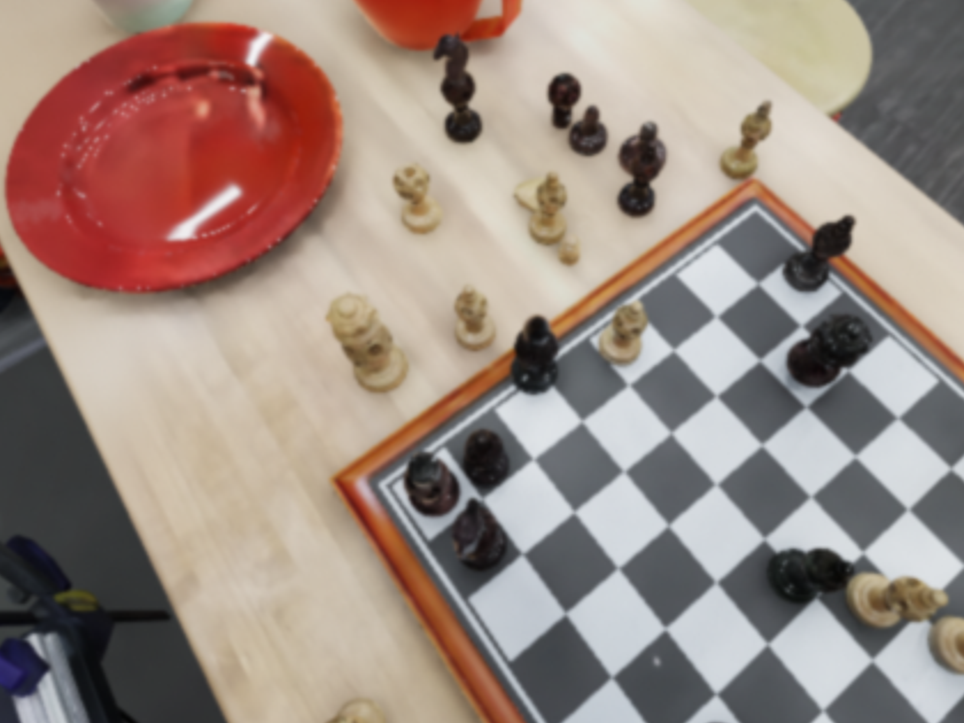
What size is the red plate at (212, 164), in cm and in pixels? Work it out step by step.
True size ≈ 25.7 cm
Opposite edges: (9, 212), (339, 102)
Size in pixels = √((339 - 9)² + (212 - 102)²) = 348 px
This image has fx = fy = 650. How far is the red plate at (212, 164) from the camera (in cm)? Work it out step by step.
Distance = focal length · true size / size in pixels = 650 · 25.7 / 348 = 48.0 cm
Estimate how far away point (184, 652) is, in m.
1.271
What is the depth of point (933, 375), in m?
0.414
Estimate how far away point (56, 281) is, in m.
0.482
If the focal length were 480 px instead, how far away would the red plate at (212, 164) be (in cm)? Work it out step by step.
Distance = focal length · true size / size in pixels = 480 · 25.7 / 348 = 35.4 cm
